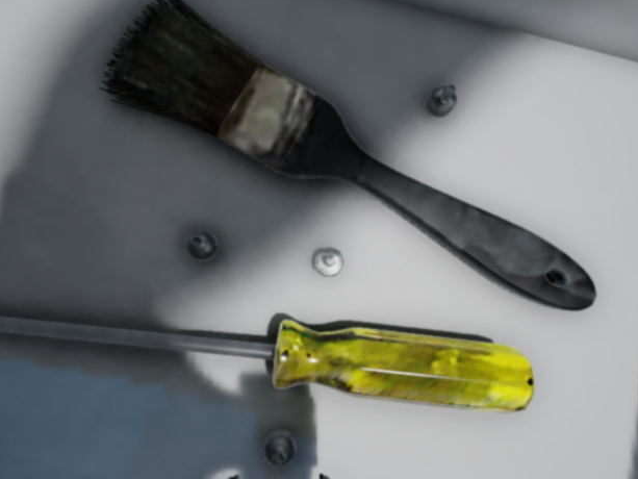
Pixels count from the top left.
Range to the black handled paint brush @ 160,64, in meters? 0.15 m
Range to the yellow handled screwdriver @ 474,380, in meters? 0.13 m
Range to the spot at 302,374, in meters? 0.13 m
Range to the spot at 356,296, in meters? 0.15 m
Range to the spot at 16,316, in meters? 0.14 m
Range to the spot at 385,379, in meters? 0.13 m
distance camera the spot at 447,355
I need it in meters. 0.13 m
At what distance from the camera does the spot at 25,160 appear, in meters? 0.15 m
